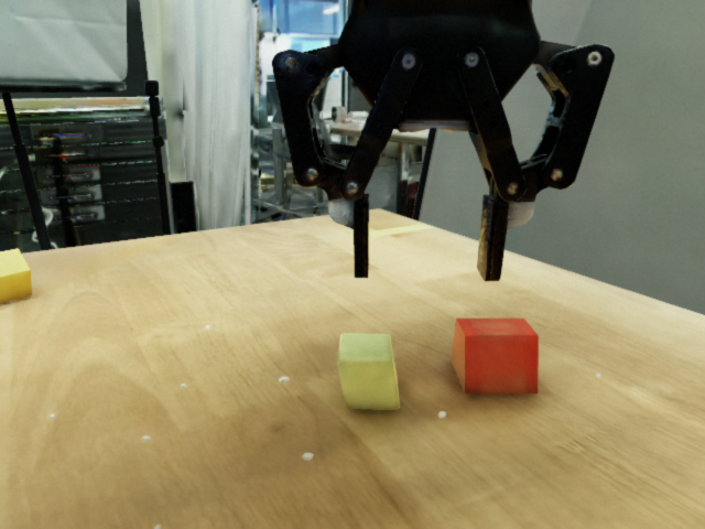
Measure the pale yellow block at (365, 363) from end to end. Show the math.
Actual span ≈ 4.2 cm
Edges: (363, 333), (370, 408)
Span in pixels = sqrt((370 - 363)^2 + (408 - 333)^2) = 75 px
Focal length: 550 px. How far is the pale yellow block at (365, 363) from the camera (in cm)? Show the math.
Distance from the camera = focal length * actual span / span in pixels = 550 * 4.2 / 75 = 30.8 cm
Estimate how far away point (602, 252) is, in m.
0.819
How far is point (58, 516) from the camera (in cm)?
22.1
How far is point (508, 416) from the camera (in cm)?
28.4
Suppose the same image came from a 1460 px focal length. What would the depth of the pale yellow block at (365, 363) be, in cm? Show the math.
Distance from the camera = focal length * actual span / span in pixels = 1460 * 4.2 / 75 = 81.8 cm
